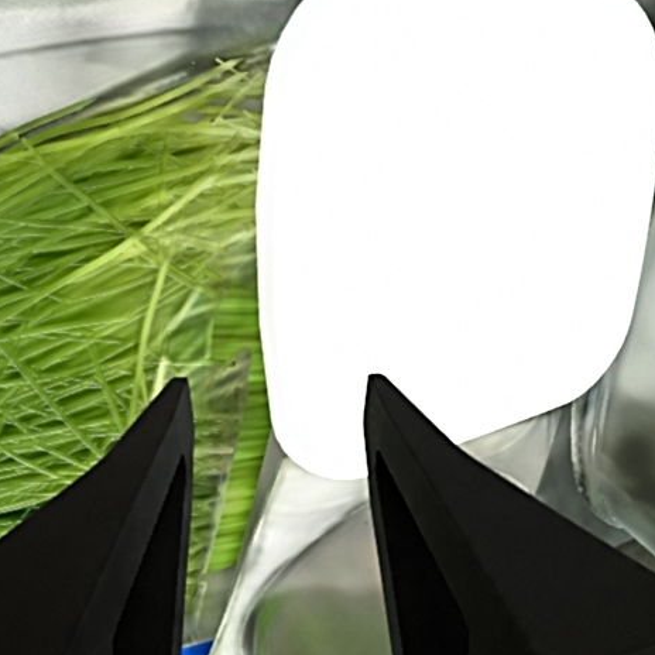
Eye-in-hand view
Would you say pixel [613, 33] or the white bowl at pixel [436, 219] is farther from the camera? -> The white bowl at pixel [436, 219].
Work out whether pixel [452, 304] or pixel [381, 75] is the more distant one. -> Pixel [452, 304].
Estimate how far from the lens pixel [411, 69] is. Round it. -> 17 cm.
